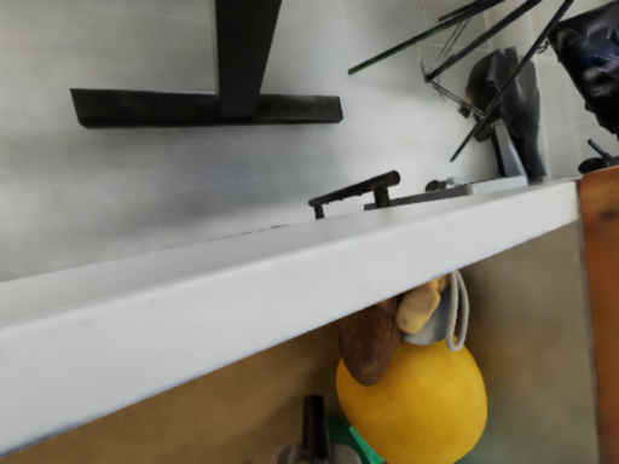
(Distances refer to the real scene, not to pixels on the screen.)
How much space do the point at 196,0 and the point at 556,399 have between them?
0.86m

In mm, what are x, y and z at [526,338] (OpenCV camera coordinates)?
(87, 43, 85)

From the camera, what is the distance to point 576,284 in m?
0.07

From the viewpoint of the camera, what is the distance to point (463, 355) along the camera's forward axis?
0.302 feet

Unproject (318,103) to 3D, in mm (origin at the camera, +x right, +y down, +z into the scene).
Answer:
(26, -366, 604)

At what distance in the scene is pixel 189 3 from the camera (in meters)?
0.52

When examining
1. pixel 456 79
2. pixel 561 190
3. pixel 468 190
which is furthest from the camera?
pixel 456 79

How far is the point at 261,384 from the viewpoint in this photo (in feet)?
0.36

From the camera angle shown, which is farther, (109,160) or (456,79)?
(456,79)

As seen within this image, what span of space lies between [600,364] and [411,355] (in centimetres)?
5.6

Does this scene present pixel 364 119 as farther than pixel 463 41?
No

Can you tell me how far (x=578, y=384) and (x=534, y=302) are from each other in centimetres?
2.9

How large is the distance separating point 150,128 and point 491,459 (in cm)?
69.4

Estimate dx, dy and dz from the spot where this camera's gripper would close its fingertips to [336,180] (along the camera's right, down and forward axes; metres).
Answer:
(0.084, -0.261, 0.558)

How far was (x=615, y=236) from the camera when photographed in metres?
0.06

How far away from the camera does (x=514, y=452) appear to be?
99 mm

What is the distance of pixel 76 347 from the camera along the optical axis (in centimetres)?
2.2

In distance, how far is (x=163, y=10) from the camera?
49.8 centimetres

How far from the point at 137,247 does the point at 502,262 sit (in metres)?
0.61

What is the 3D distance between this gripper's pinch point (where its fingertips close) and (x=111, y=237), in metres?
0.56

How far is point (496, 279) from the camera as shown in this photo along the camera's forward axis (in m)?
0.09

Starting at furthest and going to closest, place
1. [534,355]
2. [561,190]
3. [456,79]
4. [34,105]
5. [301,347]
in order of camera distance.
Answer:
1. [456,79]
2. [34,105]
3. [301,347]
4. [534,355]
5. [561,190]

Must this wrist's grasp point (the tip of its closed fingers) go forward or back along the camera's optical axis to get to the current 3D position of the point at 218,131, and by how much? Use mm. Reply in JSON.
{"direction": "forward", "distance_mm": 426}

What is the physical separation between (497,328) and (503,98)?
4.078ft

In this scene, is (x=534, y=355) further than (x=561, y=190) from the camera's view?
Yes

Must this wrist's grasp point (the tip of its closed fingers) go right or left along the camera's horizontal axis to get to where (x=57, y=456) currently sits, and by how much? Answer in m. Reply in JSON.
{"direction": "left", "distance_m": 0.093}

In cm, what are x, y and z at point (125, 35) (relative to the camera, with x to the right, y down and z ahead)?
(-40.9, -43.5, 47.0)
